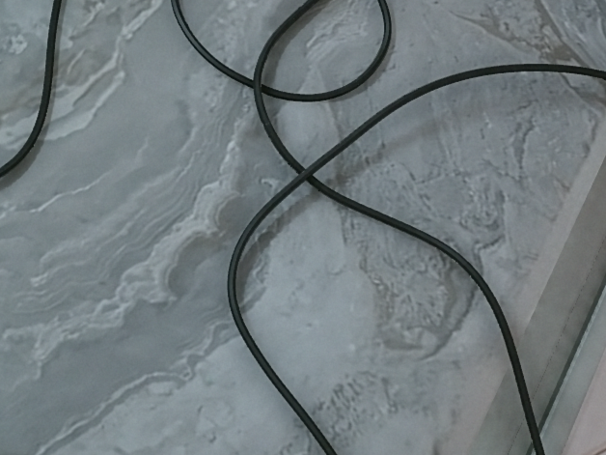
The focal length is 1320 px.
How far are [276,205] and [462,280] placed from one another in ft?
0.259

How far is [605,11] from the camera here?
58.1 cm

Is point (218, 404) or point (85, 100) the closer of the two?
point (218, 404)

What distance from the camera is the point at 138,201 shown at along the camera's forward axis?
518 millimetres

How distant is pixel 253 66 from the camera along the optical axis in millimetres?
549

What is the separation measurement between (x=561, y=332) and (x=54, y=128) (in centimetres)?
22.1

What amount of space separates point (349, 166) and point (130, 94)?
3.73 inches

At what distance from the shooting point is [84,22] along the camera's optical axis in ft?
1.805

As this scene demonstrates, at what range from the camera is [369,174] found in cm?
53.3

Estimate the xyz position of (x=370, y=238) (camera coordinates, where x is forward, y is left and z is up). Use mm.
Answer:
(521, -27, -4)

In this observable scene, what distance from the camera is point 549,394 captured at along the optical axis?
53.5 centimetres

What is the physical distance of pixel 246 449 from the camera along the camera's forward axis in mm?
480

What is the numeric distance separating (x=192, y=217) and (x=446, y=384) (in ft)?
0.386

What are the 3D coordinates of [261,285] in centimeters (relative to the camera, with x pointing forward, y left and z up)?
(50.8, 1.6, -2.2)

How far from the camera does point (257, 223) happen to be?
0.511 m

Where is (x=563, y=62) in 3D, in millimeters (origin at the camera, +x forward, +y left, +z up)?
(567, -112, 71)

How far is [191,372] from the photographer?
0.490 metres

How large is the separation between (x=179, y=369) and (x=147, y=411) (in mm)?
20

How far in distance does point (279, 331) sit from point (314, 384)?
2.4 cm
